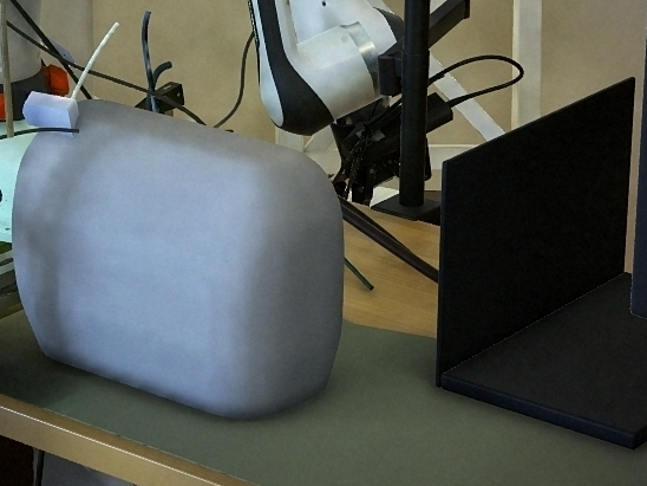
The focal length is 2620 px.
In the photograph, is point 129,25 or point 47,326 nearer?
point 47,326

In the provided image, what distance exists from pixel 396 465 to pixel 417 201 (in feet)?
2.024

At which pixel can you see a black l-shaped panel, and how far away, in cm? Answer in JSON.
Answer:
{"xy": [585, 354], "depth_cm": 240.2}

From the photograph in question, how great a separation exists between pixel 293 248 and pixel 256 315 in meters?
0.065

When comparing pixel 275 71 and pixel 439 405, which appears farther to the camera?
pixel 275 71

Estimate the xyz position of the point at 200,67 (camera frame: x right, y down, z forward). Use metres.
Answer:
(-0.172, -0.244, 3.660)

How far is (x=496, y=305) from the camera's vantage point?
2.410m

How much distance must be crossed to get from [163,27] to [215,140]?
1.324 metres

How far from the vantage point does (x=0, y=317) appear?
8.244 feet

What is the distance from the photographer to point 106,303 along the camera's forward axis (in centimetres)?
233.4

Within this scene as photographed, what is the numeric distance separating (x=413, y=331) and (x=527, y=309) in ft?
0.368

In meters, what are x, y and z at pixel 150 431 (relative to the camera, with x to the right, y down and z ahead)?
(-0.150, 0.163, 2.275)

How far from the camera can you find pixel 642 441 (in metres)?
2.258

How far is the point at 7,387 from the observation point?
2.356 meters

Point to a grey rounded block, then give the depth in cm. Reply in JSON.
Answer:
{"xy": [177, 253], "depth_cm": 227.1}

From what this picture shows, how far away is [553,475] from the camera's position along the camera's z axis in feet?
7.232

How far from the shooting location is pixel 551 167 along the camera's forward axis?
2.433 metres

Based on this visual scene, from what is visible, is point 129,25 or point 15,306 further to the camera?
point 129,25

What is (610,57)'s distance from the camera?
3.980 meters
